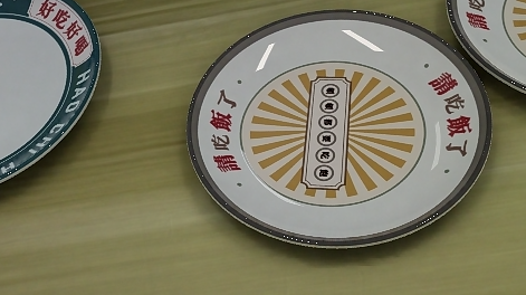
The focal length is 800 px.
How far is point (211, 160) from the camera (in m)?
0.482
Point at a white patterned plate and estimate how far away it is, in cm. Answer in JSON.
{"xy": [356, 113], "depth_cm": 49.5}
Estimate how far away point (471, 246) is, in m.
0.431
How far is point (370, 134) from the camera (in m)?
0.484
